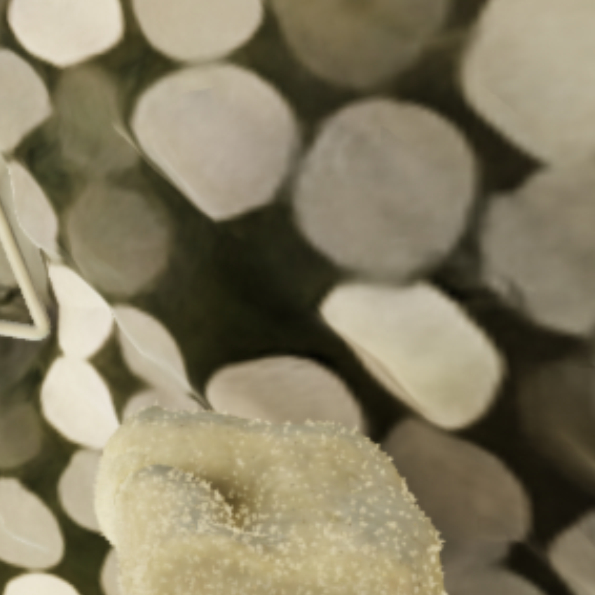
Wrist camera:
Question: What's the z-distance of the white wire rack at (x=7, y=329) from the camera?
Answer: approx. 27.6 cm

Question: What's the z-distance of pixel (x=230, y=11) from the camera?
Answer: approx. 22.4 cm

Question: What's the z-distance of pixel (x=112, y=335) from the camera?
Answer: approx. 26.5 cm

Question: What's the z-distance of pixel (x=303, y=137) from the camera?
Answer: approx. 21.7 cm

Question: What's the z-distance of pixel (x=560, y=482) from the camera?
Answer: approx. 19.7 cm

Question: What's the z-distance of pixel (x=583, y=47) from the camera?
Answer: approx. 17.6 cm

